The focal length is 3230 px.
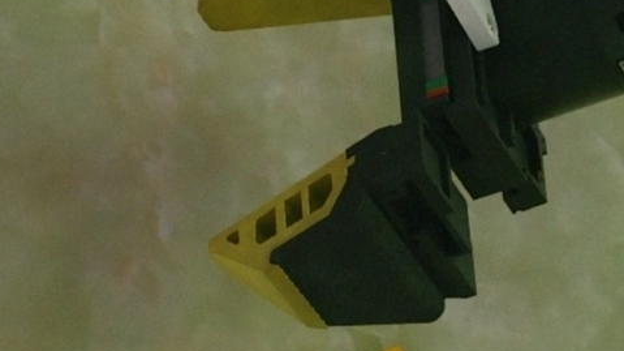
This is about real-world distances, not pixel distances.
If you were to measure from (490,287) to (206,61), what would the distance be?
134 millimetres

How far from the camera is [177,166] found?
112.8 cm

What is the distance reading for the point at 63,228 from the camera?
3.646 ft

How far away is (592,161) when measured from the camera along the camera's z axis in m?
1.138

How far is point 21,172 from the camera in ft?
3.685

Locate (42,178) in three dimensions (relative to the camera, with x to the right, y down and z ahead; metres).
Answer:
(-0.094, 0.001, 1.122)

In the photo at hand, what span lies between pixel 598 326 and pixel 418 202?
0.170 m

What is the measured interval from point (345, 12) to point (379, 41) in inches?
4.44

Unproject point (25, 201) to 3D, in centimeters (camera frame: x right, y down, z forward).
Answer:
(-9.9, 0.9, 111.7)

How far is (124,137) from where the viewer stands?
113.3 centimetres

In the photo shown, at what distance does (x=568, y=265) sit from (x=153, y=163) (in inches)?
5.85

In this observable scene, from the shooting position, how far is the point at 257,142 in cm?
113.5

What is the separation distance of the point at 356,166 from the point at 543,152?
0.261 feet

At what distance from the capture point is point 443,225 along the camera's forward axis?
3.146 feet

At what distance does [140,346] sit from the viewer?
1.087 m

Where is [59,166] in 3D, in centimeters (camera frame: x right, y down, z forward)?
(-8.8, -0.3, 112.5)

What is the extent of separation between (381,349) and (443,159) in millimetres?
154

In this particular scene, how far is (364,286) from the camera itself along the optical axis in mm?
960
